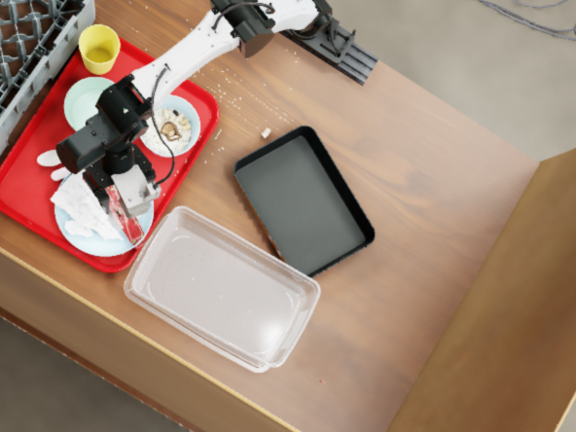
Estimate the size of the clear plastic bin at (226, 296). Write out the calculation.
Real size ≈ 32.2 cm
Opposite edges: (150, 245), (303, 329)
Apparent size = √((303 - 150)² + (329 - 245)²) = 175 px
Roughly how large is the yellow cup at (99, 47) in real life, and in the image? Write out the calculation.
Real size ≈ 9.5 cm
Opposite edges: (99, 24), (99, 74)
Apparent size = 74 - 24 = 50 px
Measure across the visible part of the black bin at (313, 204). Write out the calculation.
Real size ≈ 27.0 cm
Opposite edges: (267, 143), (339, 262)
Apparent size = √((339 - 267)² + (262 - 143)²) = 139 px
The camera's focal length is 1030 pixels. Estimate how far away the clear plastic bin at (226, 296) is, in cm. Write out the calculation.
Depth = focal length × real size / apparent size = 1030 × 32.2 / 175 = 189.5 cm
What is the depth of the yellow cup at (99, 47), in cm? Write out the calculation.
Depth = focal length × real size / apparent size = 1030 × 9.5 / 50 = 195.7 cm
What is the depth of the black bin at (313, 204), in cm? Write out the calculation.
Depth = focal length × real size / apparent size = 1030 × 27.0 / 139 = 200.1 cm
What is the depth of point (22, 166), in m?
1.94
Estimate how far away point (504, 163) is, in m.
2.09
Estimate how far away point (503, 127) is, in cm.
293.0
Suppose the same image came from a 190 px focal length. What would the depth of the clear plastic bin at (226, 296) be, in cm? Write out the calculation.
Depth = focal length × real size / apparent size = 190 × 32.2 / 175 = 35.0 cm
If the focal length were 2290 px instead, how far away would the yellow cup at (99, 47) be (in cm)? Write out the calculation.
Depth = focal length × real size / apparent size = 2290 × 9.5 / 50 = 435.1 cm
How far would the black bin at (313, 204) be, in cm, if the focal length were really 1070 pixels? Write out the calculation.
Depth = focal length × real size / apparent size = 1070 × 27.0 / 139 = 207.8 cm
